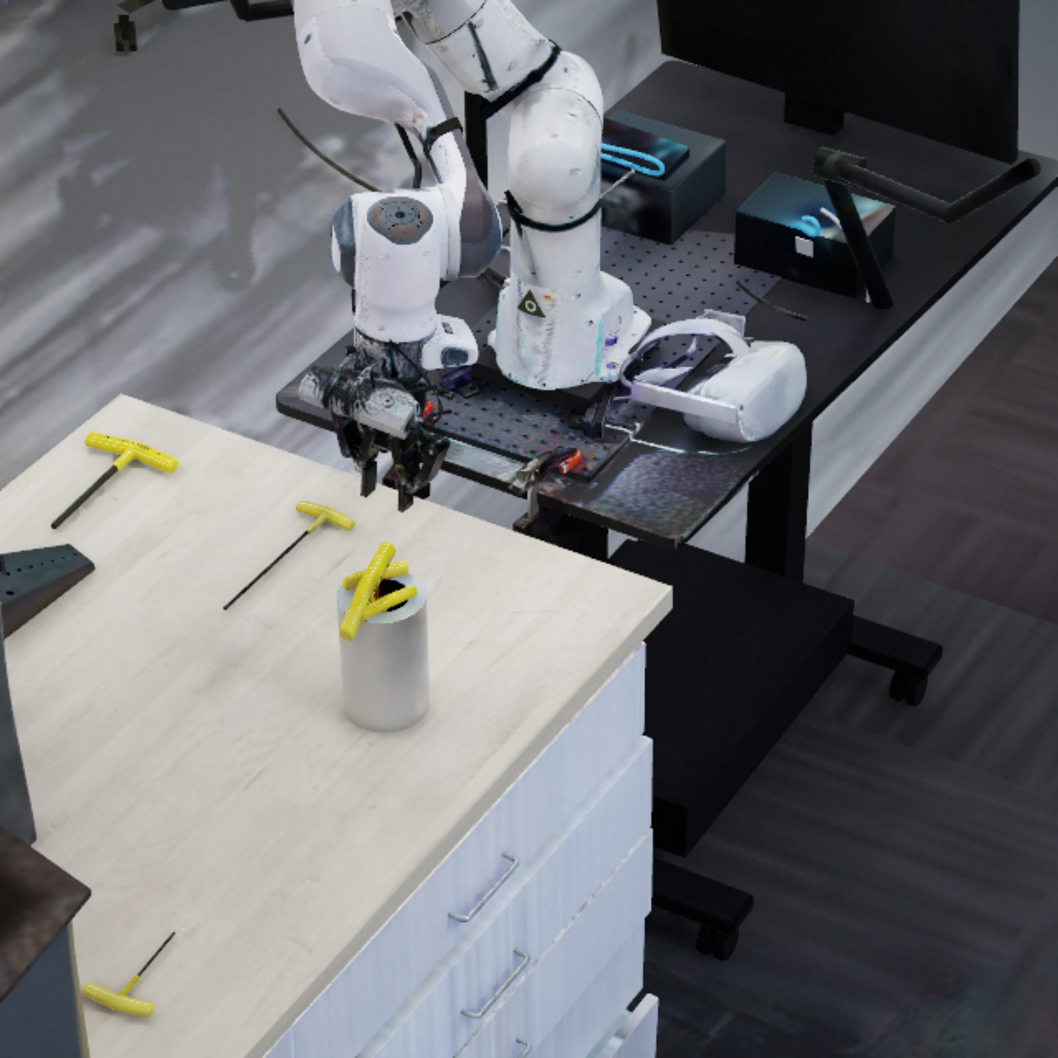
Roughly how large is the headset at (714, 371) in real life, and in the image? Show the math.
Real span ≈ 21.0 cm
Edges: (644, 335), (794, 412)
Apparent span = sqrt((794 - 644)^2 + (412 - 335)^2) = 169 px
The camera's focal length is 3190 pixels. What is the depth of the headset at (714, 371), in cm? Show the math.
Distance from the camera = focal length * real span / apparent span = 3190 * 21.0 / 169 = 396.4 cm
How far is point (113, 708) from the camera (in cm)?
360.2
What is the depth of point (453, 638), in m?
3.70
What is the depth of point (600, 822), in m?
3.79
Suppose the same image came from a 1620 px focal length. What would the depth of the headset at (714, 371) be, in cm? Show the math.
Distance from the camera = focal length * real span / apparent span = 1620 * 21.0 / 169 = 201.3 cm
